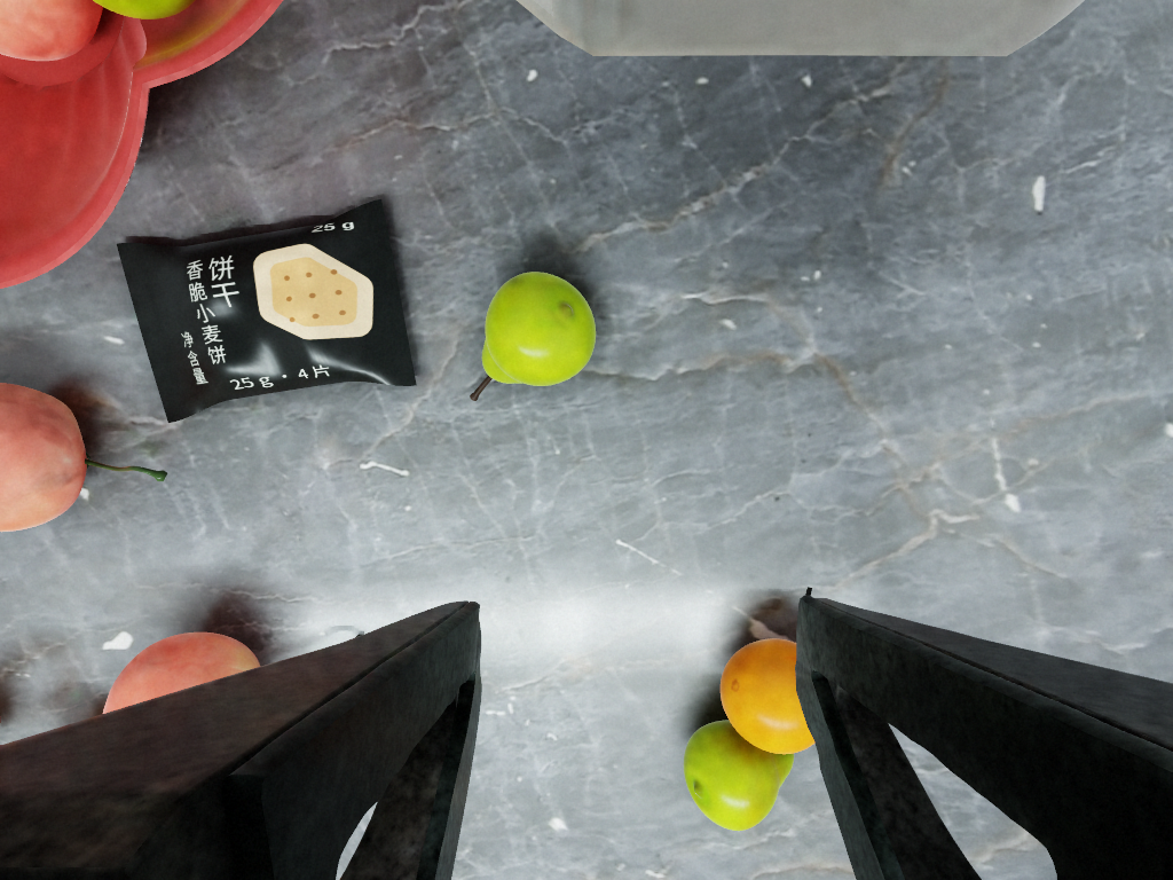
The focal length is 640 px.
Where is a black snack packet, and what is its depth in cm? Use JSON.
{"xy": [269, 344], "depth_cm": 18.5}
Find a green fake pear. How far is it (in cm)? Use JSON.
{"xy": [542, 331], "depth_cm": 16.2}
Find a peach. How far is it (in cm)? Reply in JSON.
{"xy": [32, 464], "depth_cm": 17.7}
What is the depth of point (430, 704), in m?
0.073
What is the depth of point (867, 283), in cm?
18.4
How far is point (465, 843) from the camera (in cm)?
23.3
